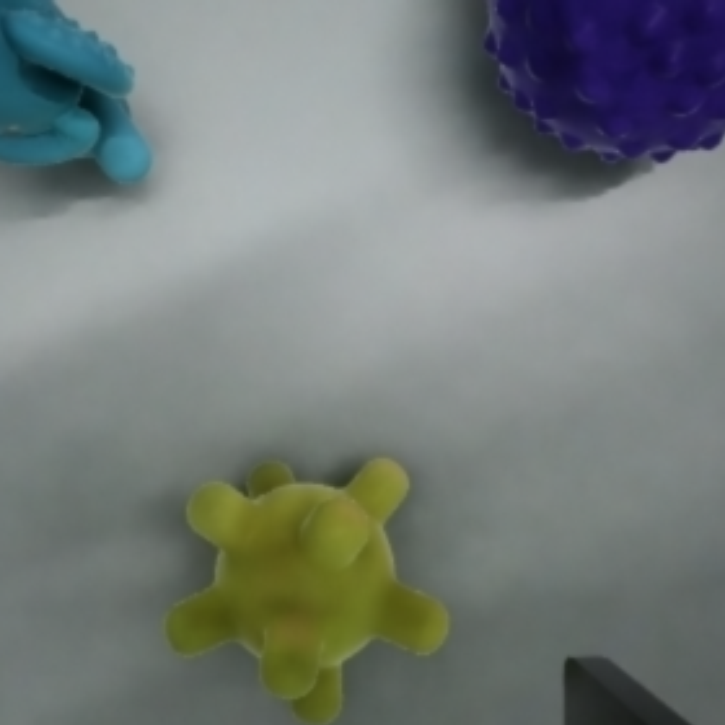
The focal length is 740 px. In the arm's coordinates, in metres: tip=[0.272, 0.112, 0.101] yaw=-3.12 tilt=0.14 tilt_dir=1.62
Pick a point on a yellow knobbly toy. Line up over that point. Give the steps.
Yellow knobbly toy: at (314, 617)
Where the gripper would land: (293, 572)
Offset right in the image ≈ 0.006 m
Offset up in the image ≈ -0.011 m
Image right, in the arm's axes = (cos(yaw), sin(yaw)) = (cos(-3.12), sin(-3.12)) = (-1.000, -0.022)
Image up, in the arm's axes = (-sin(yaw), cos(yaw)) = (0.022, -1.000)
Move = offset right · image right + offset up · image up = 0.006 · (-1.000, -0.022) + (-0.011) · (0.022, -1.000) = (-0.006, 0.011) m
Target = tip + move = (0.272, 0.112) + (-0.006, 0.011) = (0.266, 0.123) m
Length of the move = √((-0.006)² + 0.011²) = 0.013 m
Lined up before the move (within 0.02 m)? 0.013 < 0.02, so yes
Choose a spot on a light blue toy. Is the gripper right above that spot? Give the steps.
Light blue toy: at (9, 55)
Where the gripper would land: (293, 572)
Offset right in the image ≈ -0.056 m
Offset up in the image ≈ 0.115 m
Image right, in the arm's axes = (cos(yaw), sin(yaw)) = (cos(-3.12), sin(-3.12)) = (-1.000, -0.022)
Image up, in the arm's axes = (-sin(yaw), cos(yaw)) = (0.022, -1.000)
Move = offset right · image right + offset up · image up = -0.056 · (-1.000, -0.022) + 0.115 · (0.022, -1.000) = (0.059, -0.114) m
Target = tip + move = (0.272, 0.112) + (0.059, -0.114) = (0.331, -0.002) m
Length of the move = √(0.059² + (-0.114)²) = 0.128 m
Lined up (within 0.02 m)? 0.128 ≥ 0.02, so no
